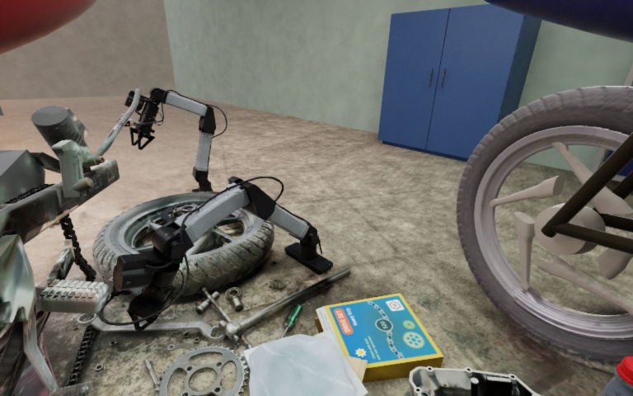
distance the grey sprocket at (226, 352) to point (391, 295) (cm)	47.7
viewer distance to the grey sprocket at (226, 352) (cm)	76.7
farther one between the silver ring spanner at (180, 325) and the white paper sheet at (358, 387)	silver ring spanner
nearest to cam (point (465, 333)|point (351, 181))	point (465, 333)
